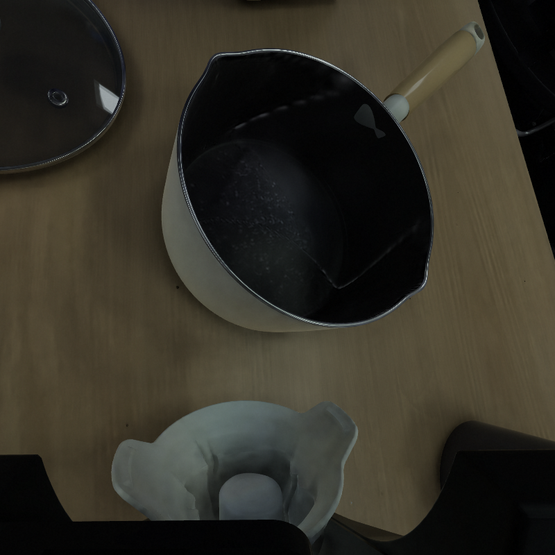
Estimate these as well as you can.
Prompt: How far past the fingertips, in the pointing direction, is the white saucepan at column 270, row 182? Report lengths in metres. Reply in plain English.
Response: Counting only the direction the gripper points, the white saucepan at column 270, row 182 is ahead of the jaw tips by 0.146 m.

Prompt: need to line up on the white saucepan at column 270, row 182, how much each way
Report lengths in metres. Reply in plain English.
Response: Along its own axes, the gripper should go toward the white saucepan at column 270, row 182 by 0.023 m to the right and 0.156 m up.

